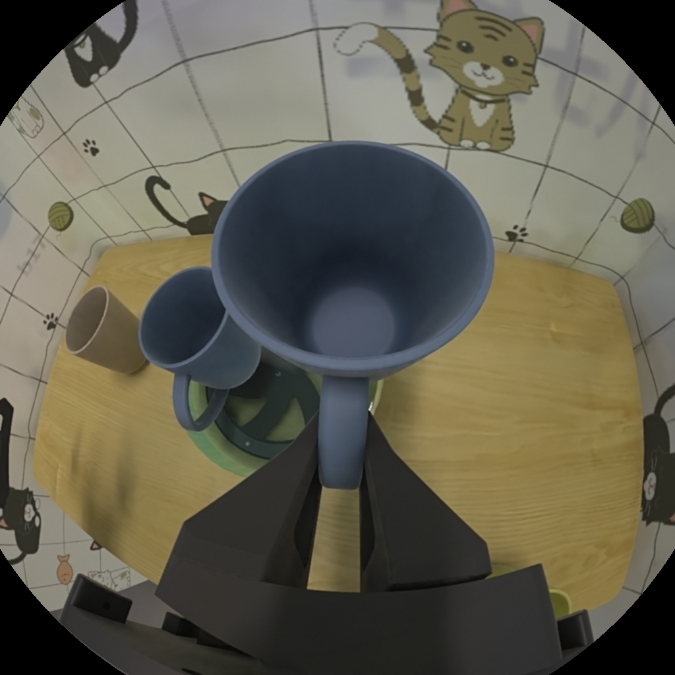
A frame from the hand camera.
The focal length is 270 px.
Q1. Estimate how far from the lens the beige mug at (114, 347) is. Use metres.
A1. Depth: 0.236 m.

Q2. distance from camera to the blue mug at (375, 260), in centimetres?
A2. Somewhere near 15.5 cm.

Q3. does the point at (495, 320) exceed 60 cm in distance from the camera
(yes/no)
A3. No

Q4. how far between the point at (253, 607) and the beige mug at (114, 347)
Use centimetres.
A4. Just about 31.6 cm.

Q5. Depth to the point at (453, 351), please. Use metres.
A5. The depth is 0.276 m.

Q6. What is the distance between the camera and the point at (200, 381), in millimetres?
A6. Roughly 209 mm.

